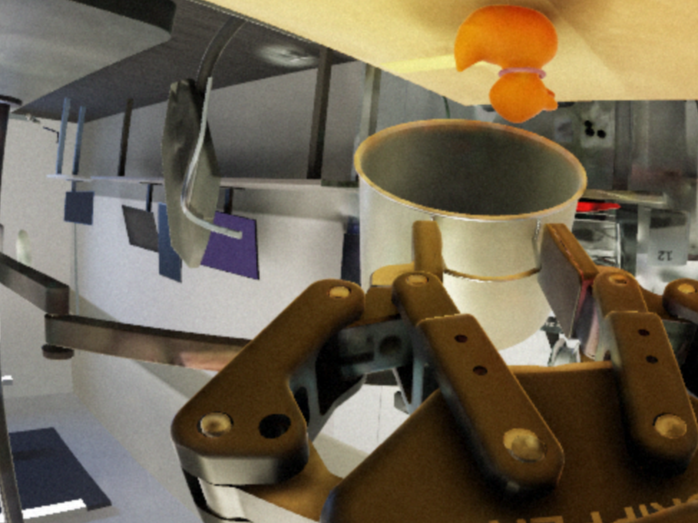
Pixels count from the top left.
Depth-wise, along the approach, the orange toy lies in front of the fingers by 7.9 cm.
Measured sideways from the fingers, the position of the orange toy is 3.2 cm to the right.
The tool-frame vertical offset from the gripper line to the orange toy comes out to 6.1 cm up.
